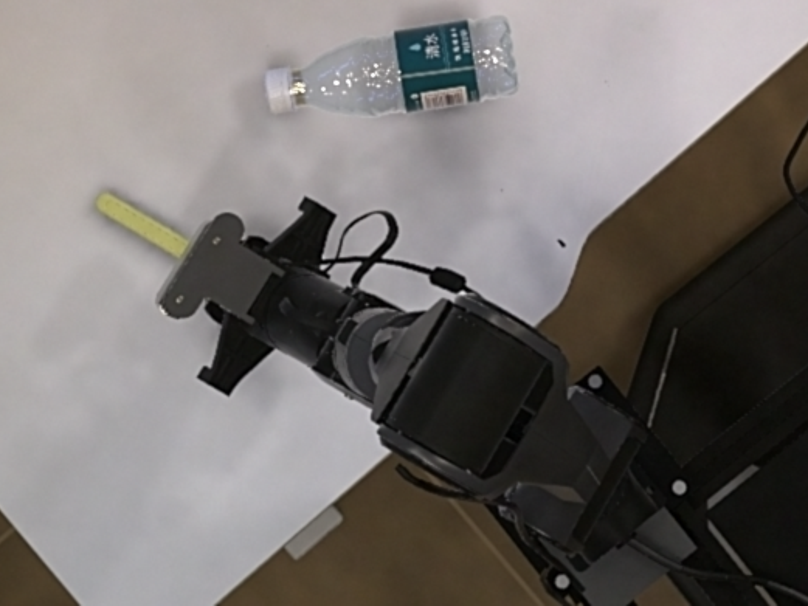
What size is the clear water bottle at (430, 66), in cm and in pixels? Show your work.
True size ~ 15.9 cm
Edge pixels: (290, 89), (513, 54)
Size in pixels = sqrt((513 - 290)**2 + (89 - 54)**2) = 226 px
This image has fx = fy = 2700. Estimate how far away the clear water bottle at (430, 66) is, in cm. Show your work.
Depth = focal length * true size / size in pixels = 2700 * 15.9 / 226 = 190.0 cm
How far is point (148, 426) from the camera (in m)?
1.904
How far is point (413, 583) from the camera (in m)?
2.627
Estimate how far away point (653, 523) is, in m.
1.865
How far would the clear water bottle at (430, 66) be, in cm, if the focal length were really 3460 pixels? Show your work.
Depth = focal length * true size / size in pixels = 3460 * 15.9 / 226 = 243.4 cm
